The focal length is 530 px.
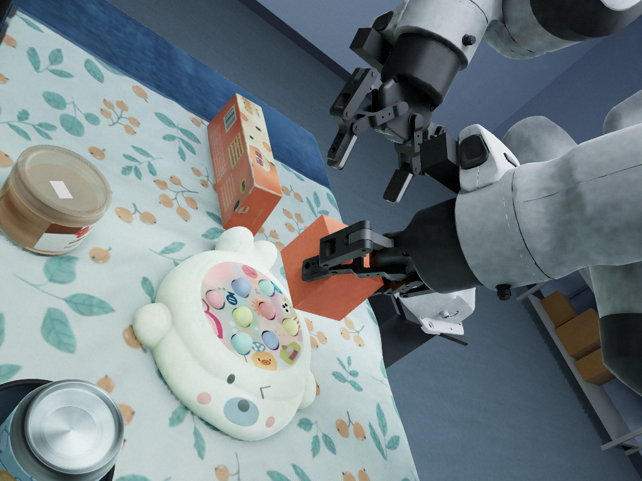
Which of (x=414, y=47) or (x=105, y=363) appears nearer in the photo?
(x=105, y=363)

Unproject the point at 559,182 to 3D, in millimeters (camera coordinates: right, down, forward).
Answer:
(157, -38, 349)

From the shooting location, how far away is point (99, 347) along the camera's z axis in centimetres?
47.5

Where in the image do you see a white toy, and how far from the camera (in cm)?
(227, 343), 52.1 cm

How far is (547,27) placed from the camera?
51.7 cm

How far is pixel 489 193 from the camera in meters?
0.382

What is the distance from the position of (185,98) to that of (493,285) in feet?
2.154

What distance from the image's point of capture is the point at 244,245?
2.127 ft

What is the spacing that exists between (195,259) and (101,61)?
383 mm

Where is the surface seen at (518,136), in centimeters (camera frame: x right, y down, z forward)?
(32.9, -17.4, 88.2)

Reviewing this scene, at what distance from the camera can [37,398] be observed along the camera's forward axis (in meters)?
0.262

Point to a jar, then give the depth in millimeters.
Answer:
[32,235], 468 millimeters

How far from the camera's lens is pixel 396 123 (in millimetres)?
563

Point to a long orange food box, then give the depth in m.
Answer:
(247, 148), 0.732 m

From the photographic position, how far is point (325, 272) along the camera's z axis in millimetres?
483

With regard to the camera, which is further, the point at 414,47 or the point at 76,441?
the point at 414,47

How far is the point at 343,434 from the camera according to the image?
2.080ft

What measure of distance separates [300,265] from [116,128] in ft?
1.137

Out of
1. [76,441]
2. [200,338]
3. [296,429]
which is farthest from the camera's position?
[296,429]

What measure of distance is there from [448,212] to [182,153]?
1.566 feet
